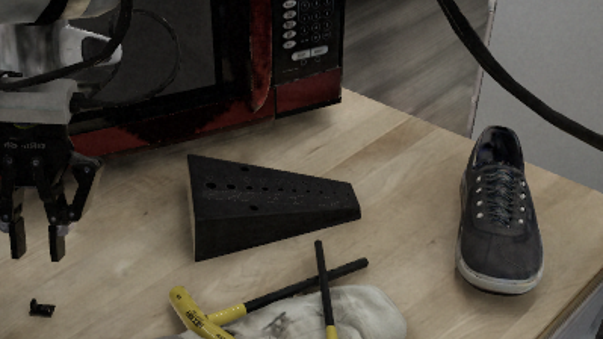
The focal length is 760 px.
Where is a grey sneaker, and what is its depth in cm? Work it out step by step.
Pixel: (493, 217)
Opposite edges: (460, 211), (534, 211)
Apparent span = 534 - 460 = 74 px
Real span ~ 8.2 cm
Depth = focal length * real span / apparent span = 760 * 8.2 / 74 = 84.2 cm
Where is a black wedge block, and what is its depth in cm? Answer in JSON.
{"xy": [216, 200], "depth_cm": 83.9}
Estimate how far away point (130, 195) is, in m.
0.928
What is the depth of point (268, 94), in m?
0.976
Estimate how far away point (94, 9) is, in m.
0.578
